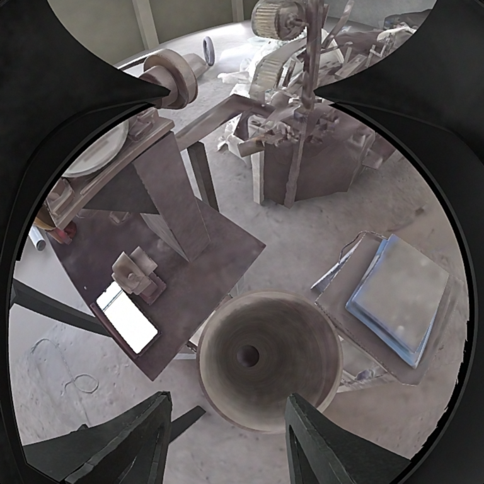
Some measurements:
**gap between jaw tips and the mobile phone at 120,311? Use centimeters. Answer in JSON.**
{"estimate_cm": 44.2}

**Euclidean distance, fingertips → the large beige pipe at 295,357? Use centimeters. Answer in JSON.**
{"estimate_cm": 23.6}

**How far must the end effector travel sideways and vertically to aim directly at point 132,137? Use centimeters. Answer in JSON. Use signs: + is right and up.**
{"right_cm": -11.8, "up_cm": 16.7}

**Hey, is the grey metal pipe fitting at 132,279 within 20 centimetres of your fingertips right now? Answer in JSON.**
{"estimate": false}

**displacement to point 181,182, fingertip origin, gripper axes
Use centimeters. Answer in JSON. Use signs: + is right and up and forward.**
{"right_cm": -8.3, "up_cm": 12.2, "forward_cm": 27.2}

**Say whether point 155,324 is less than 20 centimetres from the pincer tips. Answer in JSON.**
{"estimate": false}

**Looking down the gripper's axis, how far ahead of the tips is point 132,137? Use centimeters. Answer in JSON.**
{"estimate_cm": 17.2}

